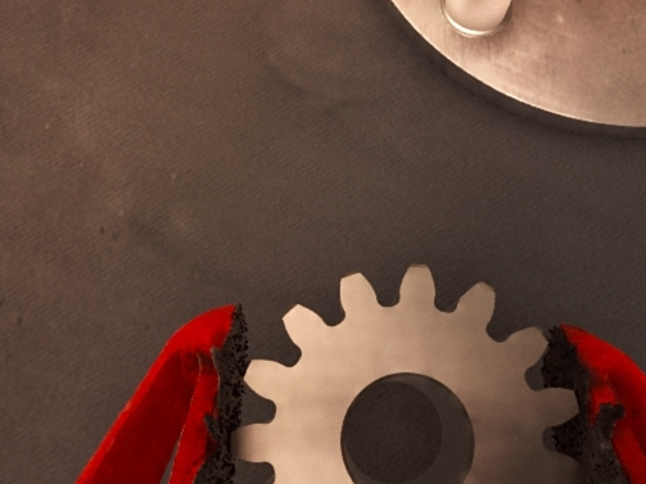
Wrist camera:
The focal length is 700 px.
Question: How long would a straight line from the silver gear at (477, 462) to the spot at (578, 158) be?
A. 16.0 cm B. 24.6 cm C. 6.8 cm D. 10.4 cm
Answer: D.

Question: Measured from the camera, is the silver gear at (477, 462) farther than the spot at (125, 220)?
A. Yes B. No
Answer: B.

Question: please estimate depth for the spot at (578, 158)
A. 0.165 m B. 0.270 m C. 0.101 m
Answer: A.

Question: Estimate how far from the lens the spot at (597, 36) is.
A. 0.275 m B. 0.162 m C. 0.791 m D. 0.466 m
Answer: B.

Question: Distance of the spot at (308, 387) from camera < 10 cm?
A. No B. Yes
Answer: B.

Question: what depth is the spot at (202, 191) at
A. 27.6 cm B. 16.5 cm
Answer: B.

